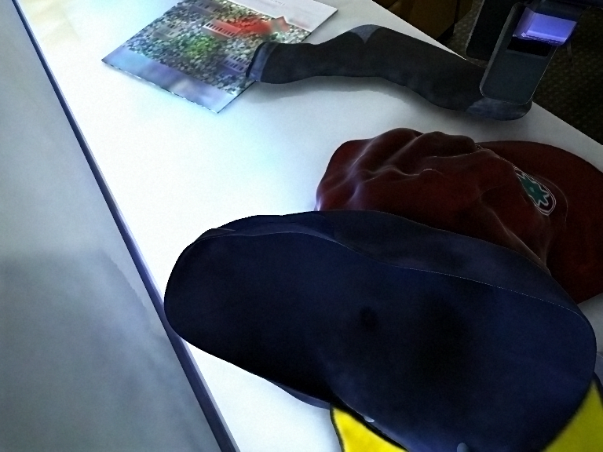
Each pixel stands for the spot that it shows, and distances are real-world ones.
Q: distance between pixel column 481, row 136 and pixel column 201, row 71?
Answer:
33.8 cm
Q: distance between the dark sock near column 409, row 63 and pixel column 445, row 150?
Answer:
20.4 cm
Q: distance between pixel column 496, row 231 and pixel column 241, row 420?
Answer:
22.0 cm
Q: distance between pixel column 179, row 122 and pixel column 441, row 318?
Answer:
37.0 cm
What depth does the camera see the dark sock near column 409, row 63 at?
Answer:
44.8 cm
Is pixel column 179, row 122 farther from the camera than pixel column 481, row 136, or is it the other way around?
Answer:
Pixel column 179, row 122
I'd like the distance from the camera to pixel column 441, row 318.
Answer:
24.1 cm
